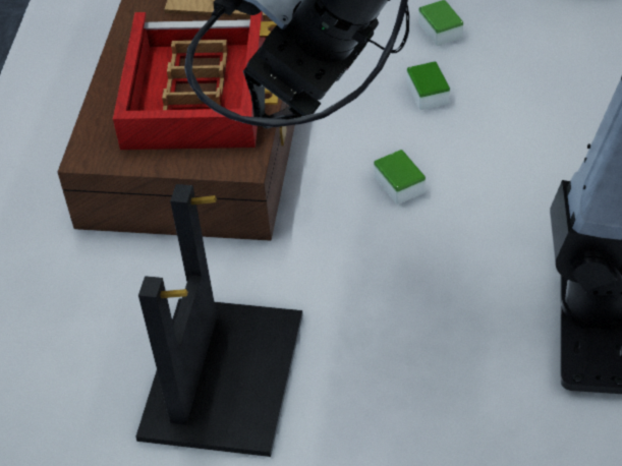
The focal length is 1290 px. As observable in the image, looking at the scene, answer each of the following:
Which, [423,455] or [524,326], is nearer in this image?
[423,455]

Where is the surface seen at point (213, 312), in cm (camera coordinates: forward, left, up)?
(129.9, 9.8, -8.0)

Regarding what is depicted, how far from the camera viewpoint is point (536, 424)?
1218 mm

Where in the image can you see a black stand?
(212, 400)

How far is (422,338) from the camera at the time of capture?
4.246 feet

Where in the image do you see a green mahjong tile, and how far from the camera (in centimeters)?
(443, 27), 157.6 centimeters

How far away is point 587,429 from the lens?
1210 millimetres

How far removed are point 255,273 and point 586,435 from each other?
38.3cm

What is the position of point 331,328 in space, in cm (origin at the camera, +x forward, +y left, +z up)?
(131.0, -2.1, -9.6)

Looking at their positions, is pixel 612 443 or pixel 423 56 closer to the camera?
pixel 612 443

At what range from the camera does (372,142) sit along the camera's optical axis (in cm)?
148.6

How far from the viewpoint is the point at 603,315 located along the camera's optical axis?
1.253 metres

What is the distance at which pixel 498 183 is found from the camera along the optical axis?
143.1 cm

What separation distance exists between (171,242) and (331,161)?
0.208m

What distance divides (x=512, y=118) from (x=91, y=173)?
19.36 inches

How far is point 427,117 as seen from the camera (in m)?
1.509

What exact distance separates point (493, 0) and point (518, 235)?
0.404 m

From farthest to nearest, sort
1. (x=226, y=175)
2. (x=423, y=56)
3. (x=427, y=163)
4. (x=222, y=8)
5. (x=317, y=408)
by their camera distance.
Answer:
(x=423, y=56), (x=427, y=163), (x=226, y=175), (x=317, y=408), (x=222, y=8)

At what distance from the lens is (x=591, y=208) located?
1.144 metres
